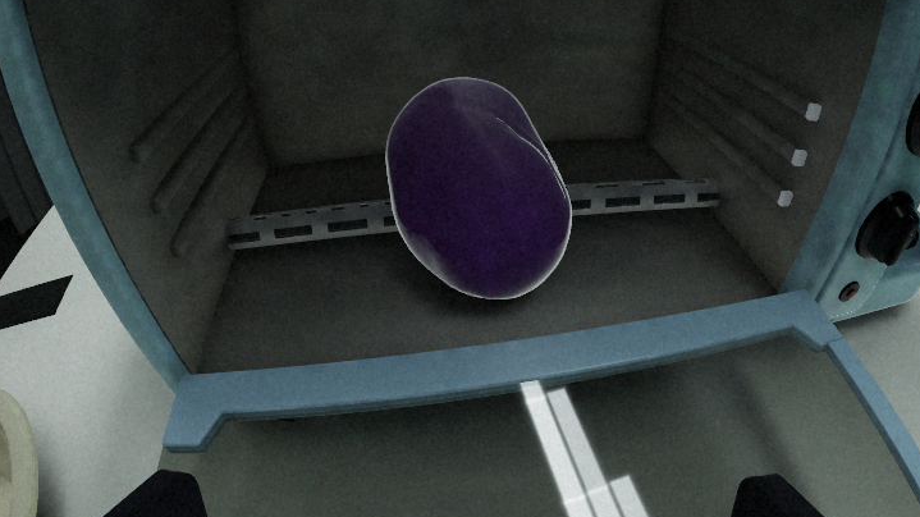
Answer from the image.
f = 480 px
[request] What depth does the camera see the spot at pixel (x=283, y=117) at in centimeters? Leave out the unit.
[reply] 25.7
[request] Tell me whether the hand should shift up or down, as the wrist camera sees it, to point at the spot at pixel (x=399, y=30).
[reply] up
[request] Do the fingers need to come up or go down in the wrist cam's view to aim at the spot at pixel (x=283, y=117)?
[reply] up
